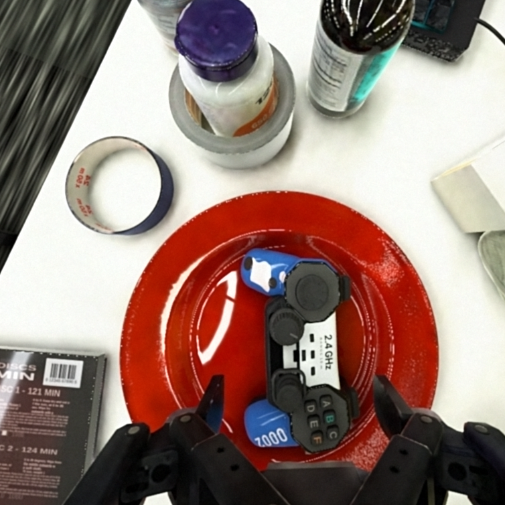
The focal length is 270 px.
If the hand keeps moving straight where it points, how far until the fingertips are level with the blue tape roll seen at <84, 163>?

About 60 mm.

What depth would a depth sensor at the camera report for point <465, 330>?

Looks like 242 mm.

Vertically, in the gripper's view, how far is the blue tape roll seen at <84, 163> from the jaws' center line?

Looks like 157 mm up.

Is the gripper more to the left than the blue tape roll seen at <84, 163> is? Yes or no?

no

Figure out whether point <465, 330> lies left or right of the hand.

Confirmed: right.

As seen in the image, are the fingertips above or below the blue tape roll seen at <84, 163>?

The fingertips appear below the blue tape roll seen at <84, 163> in the image.

